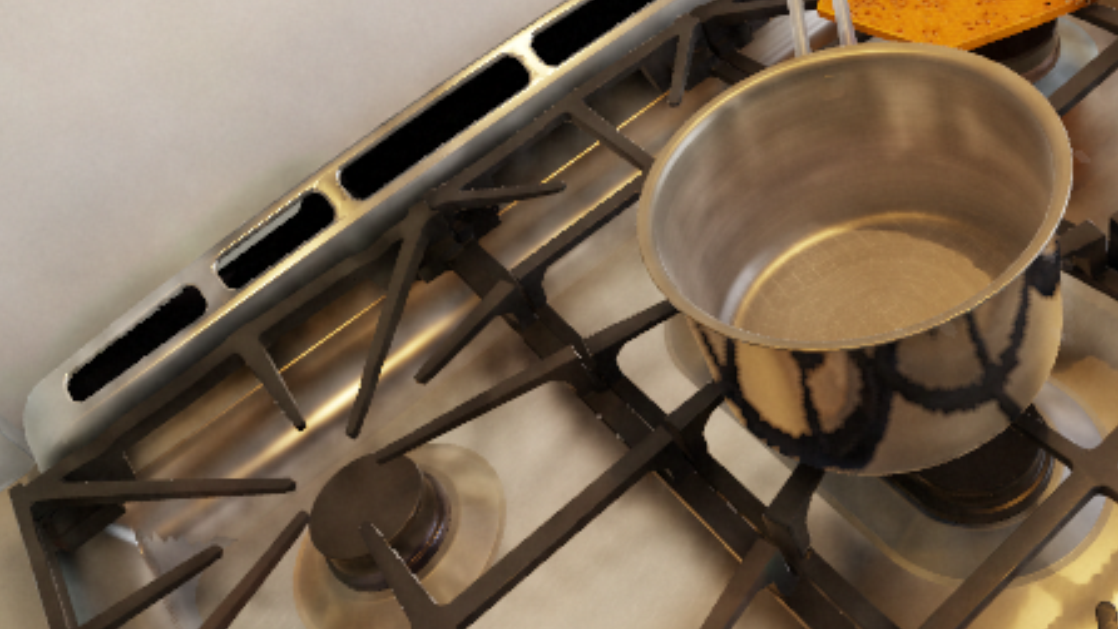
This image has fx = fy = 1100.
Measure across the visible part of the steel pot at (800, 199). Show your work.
Physical size ≈ 18.7 cm
Opposite edges: (712, 97), (1038, 390)
Apparent size = √((1038 − 712)² + (390 − 97)²) = 438 px
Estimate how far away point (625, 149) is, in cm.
65.9
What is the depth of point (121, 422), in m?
0.61
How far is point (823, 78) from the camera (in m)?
0.50
